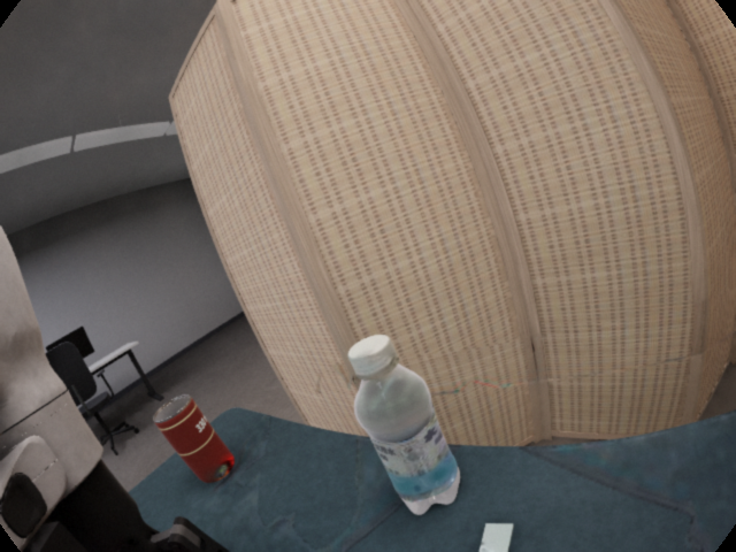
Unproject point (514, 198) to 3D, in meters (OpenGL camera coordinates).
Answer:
(0.367, 0.194, -0.689)

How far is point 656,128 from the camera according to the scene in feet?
1.231

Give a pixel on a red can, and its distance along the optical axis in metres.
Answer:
(194, 430), 0.310 metres

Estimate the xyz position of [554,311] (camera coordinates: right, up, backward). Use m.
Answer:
(0.512, -0.096, -0.727)

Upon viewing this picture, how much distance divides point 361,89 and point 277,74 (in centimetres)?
20.9

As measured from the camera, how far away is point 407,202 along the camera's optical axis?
2.302 feet

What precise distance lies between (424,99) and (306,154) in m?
0.322

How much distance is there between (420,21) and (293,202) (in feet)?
1.970

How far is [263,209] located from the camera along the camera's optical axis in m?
0.734

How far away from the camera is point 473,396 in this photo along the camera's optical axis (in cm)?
82.6

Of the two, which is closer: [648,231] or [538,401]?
[648,231]

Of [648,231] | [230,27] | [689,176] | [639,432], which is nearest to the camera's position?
[689,176]

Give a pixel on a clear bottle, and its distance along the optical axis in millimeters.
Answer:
(382, 414), 188 millimeters

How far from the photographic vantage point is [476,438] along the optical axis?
864mm

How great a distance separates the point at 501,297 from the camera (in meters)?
0.775

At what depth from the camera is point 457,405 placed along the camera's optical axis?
82.6 centimetres

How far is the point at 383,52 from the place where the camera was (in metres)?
0.624

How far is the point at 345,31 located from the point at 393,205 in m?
0.479
